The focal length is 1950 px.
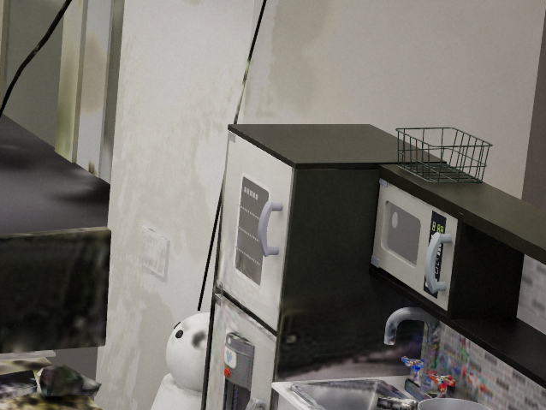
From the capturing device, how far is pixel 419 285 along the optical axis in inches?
123.92

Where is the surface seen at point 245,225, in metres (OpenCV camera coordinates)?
(-0.048, 0.036, 3.405)

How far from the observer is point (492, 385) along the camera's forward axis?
317.1cm

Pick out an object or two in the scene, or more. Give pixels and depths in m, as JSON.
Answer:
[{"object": "wire basket", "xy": [455, 181], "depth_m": 3.157}, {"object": "freezer door", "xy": [256, 178], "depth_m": 3.358}, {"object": "microwave door", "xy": [426, 266], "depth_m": 3.050}]

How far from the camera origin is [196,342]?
12.039ft

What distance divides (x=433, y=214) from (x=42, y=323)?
6.715 feet

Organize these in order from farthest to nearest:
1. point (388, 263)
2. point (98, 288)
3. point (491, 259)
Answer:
point (98, 288)
point (388, 263)
point (491, 259)

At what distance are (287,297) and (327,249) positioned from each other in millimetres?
104

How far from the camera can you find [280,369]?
3.291m

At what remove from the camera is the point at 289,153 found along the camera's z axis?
3.275 meters

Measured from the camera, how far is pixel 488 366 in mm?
3183

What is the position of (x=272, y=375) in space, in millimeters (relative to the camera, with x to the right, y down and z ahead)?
(-1, 288, 3304)

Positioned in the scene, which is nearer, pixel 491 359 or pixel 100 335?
pixel 491 359

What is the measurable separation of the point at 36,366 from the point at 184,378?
1.310 metres

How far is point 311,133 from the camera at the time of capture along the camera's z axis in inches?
135.90

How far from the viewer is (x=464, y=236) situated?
9.913ft

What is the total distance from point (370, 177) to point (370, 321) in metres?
0.254

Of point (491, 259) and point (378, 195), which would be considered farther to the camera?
point (378, 195)
